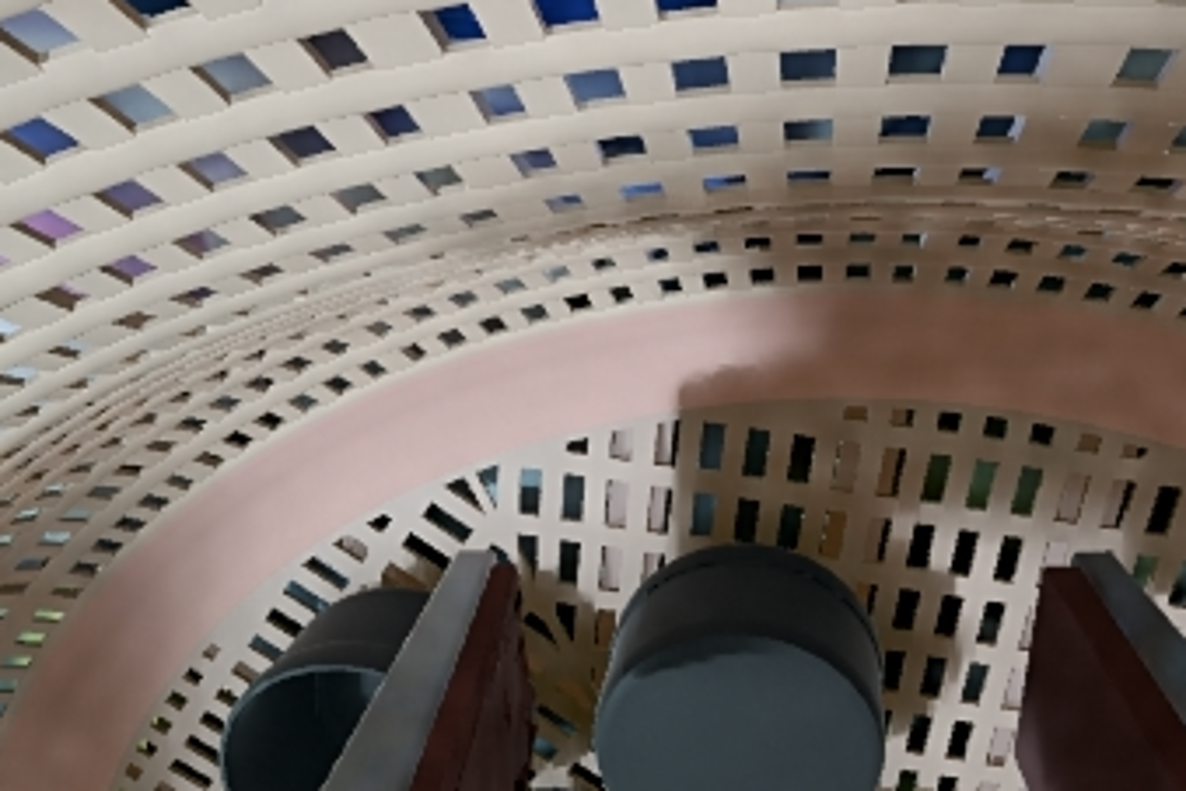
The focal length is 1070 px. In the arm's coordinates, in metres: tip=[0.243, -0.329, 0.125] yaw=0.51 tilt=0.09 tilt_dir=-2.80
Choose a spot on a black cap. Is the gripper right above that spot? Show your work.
Black cap: at (729, 659)
Spot straight below the gripper: (787, 489)
Offset right in the image ≈ -0.006 m
Offset up in the image ≈ -0.006 m
Image right, in the arm's axes = (cos(yaw), sin(yaw)) = (cos(0.51), sin(0.51)) = (0.873, 0.488)
Image up, in the arm's axes = (-sin(yaw), cos(yaw)) = (-0.488, 0.873)
Move = offset right × image right + offset up × image up = -0.006 × (0.873, 0.488) + (-0.006) × (-0.488, 0.873) = (-0.002, -0.008) m
New position = tip + move = (0.243, -0.329) + (-0.002, -0.008) = (0.241, -0.337) m
Distance to move = √((-0.002)² + (-0.008)²) = 0.008 m
Lined up (within 0.02 m)? 0.008 < 0.02, so yes
